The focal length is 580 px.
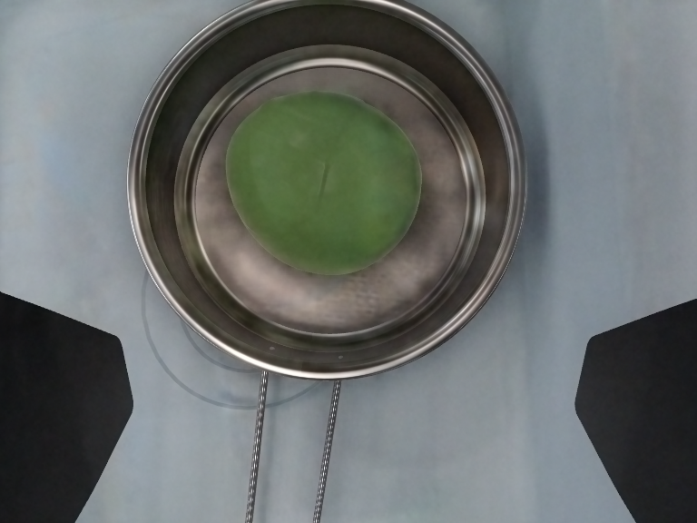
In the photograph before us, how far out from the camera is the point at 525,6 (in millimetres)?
160

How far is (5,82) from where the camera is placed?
0.177 meters

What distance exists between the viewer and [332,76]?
0.576 ft

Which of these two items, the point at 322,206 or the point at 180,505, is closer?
the point at 322,206

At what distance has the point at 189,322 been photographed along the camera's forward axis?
0.465 feet

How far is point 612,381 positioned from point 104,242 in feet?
0.490

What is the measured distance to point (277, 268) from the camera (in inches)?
6.73

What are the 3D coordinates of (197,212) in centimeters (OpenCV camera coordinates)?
(-4.5, -1.4, 17.2)

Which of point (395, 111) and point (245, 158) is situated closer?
point (245, 158)

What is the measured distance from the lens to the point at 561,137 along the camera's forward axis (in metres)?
0.143

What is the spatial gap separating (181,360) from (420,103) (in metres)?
0.105

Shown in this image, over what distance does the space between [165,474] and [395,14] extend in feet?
0.467

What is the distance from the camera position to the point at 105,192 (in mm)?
174

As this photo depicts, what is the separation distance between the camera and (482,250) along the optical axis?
159 millimetres

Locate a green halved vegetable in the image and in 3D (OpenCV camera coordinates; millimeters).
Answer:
[292, 182], at (-14, -19, 140)

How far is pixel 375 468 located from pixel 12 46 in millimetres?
168

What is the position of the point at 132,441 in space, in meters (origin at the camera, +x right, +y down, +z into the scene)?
(-0.063, 0.052, 0.168)
